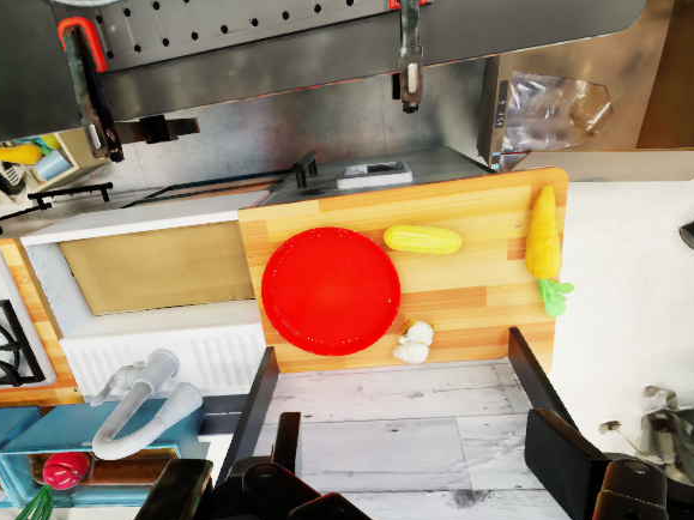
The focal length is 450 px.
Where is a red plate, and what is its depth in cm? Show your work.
Pixel: (315, 296)
Edges: (261, 291), (401, 291)
Size in the image = 401 − 261 = 140 px
Actual size ≈ 18.4 cm
Distance from the camera = focal length × actual size ÷ size in the image = 450 × 18.4 ÷ 140 = 59.1 cm
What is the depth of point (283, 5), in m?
0.35
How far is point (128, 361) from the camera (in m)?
0.69
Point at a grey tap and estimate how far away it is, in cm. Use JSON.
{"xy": [109, 451], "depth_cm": 47.8}
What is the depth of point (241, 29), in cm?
35.7
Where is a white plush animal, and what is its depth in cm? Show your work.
Pixel: (418, 349)
Edges: (407, 362), (421, 319)
Size in the image = √((421 − 407)² + (362 − 319)²) = 45 px
Actual size ≈ 6.1 cm
Distance from the camera = focal length × actual size ÷ size in the image = 450 × 6.1 ÷ 45 = 61.0 cm
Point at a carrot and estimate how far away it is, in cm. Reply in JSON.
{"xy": [544, 223], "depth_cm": 50.8}
